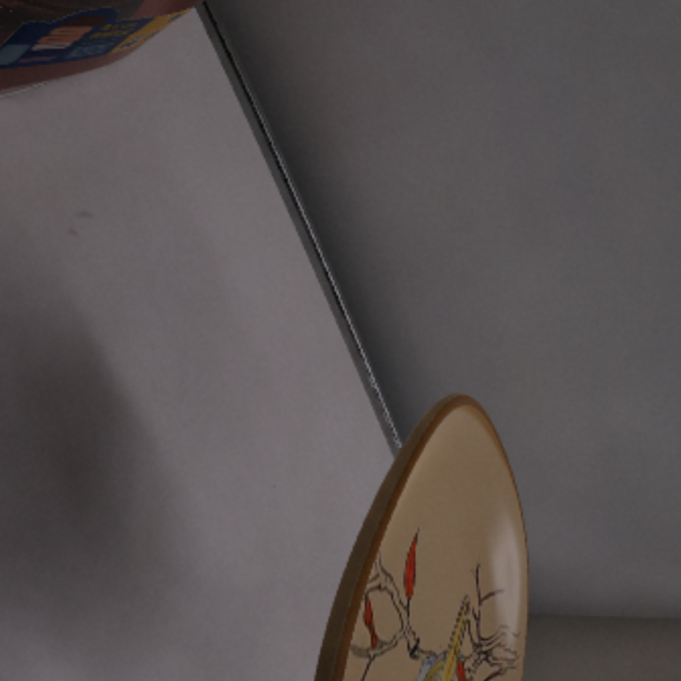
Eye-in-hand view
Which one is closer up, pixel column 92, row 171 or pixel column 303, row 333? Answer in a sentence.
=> The nearer to the camera, of pixel column 92, row 171 and pixel column 303, row 333, is pixel column 92, row 171.
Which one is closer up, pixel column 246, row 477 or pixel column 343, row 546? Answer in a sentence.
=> The nearer to the camera, of pixel column 246, row 477 and pixel column 343, row 546, is pixel column 246, row 477.
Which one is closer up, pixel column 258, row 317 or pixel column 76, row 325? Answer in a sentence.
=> The nearer to the camera, of pixel column 258, row 317 and pixel column 76, row 325, is pixel column 76, row 325.
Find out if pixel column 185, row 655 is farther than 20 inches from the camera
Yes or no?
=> No
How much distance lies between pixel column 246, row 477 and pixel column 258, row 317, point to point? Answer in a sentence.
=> The distance from pixel column 246, row 477 to pixel column 258, row 317 is 5.4 inches.
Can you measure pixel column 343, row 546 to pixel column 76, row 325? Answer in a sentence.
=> The distance from pixel column 343, row 546 to pixel column 76, row 325 is 13.6 inches.
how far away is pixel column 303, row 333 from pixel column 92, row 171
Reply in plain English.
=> Straight-line distance, pixel column 92, row 171 to pixel column 303, row 333: 9.9 inches.
